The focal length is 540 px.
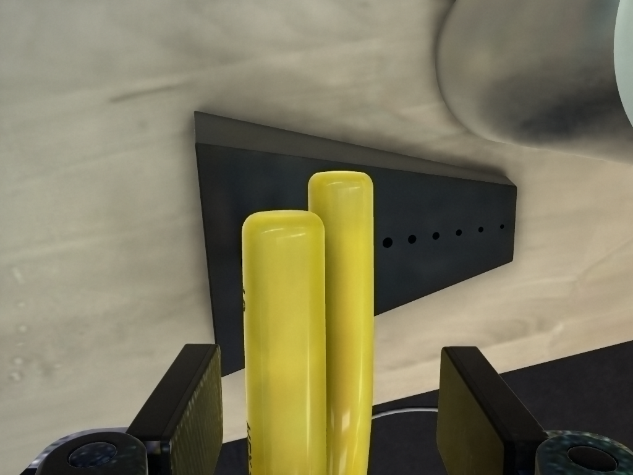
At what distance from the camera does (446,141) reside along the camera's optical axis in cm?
33.2

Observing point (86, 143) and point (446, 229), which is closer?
point (86, 143)

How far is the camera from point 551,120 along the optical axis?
0.223 meters

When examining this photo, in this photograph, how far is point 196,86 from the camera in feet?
0.988

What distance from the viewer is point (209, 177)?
0.881ft

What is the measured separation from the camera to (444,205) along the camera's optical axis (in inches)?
12.48

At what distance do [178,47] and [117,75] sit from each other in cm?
3.7

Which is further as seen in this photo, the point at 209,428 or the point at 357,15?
the point at 357,15

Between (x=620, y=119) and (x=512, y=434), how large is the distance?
0.149 metres

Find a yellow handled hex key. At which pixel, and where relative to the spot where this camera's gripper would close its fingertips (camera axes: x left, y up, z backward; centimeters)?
(281, 399), offset (1.1, -0.5, -1.0)

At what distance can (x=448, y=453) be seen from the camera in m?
0.099

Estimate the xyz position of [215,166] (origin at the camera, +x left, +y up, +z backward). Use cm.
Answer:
(5.0, 3.6, -26.8)

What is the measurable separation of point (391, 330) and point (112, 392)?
0.183 m

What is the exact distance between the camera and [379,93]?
0.318 metres

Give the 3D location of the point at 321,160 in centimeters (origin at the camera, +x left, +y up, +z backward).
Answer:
(-0.3, 4.1, -28.6)

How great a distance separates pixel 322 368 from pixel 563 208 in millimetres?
287

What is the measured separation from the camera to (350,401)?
0.146 meters

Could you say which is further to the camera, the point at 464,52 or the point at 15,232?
the point at 15,232
